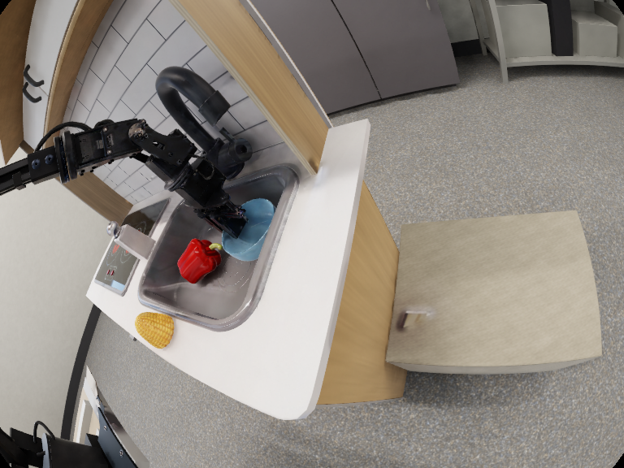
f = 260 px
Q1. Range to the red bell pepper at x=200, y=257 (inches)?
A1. 13.2 inches

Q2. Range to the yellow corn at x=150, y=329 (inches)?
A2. 8.7 inches

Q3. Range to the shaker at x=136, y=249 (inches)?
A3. 13.9 inches

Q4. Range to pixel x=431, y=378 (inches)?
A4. 21.3 inches

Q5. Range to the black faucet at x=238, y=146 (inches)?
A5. 12.3 inches

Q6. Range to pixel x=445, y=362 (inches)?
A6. 13.6 inches

